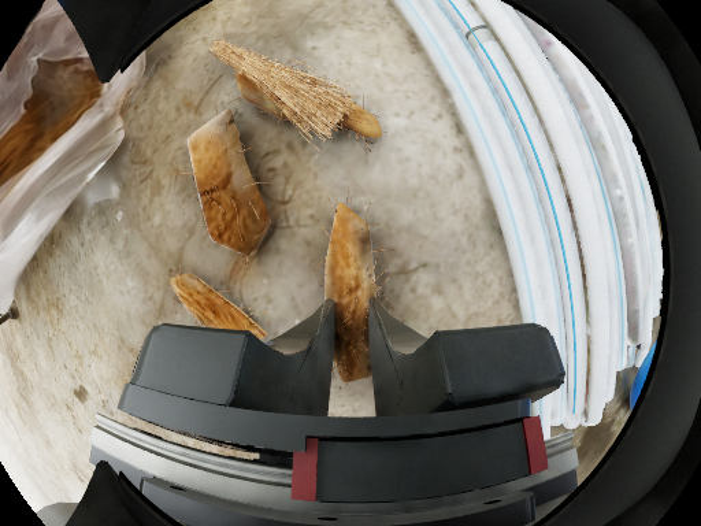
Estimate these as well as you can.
What distance is the brown chunk located at x=225, y=171 from the camera at (centimetres)? A rough figure will do. Use a full sentence. Answer: The range from the camera to the brown chunk located at x=225, y=171 is 13 cm.
Camera-to-stacked pipe located at x=464, y=48 range (centimetres)? A rough figure will do. Use a full sentence. Answer: In this image, the depth of the stacked pipe located at x=464, y=48 is roughly 13 cm.
Quick one: depth of the long white pipe located at x=527, y=133 (centimetres)? A rough figure will do. Use a full sentence. Answer: The distance between the lens and the long white pipe located at x=527, y=133 is 12 cm.
